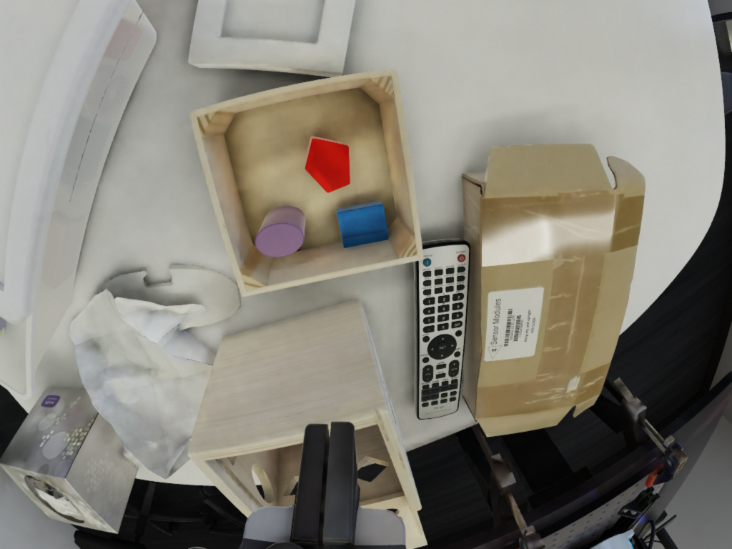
Between the spot at pixel (x=356, y=481) and the tissue box at (x=95, y=472), the one that lies farther from the camera is the tissue box at (x=95, y=472).
The estimated depth of the remote control at (x=442, y=310) from the camera is 32 cm.
The distance from the blue block at (x=374, y=227) to the red pentagon block at (x=330, y=169) is 7 cm.
The camera sees the blue block at (x=374, y=227) at a depth of 28 cm.
Comparing how far the red pentagon block at (x=330, y=169) and the white crumpled tissue paper at (x=137, y=367) are from the camera, the nearer is the red pentagon block.
Looking through the camera, the spot at pixel (x=535, y=91) is about 27 cm away.
The z-distance from the camera to the spot at pixel (x=328, y=43) is 22 cm.
The photo places the spot at pixel (x=295, y=58) at a depth of 22 cm.
